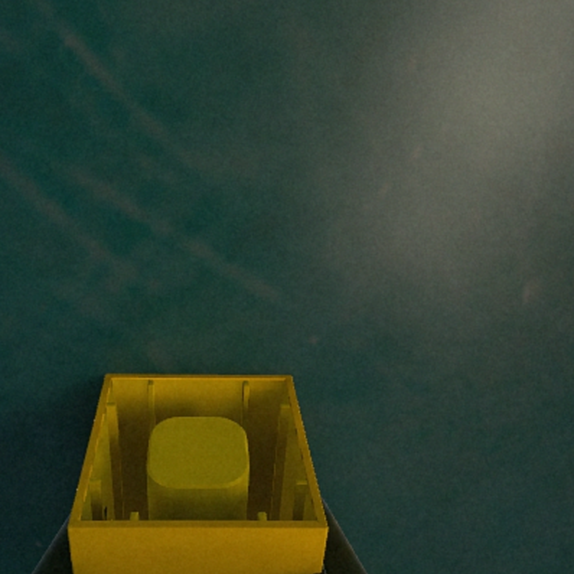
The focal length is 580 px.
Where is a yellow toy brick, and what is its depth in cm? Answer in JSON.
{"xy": [175, 475], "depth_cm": 8.0}
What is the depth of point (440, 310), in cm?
9.4
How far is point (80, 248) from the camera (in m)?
0.088
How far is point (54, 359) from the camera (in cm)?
9.7
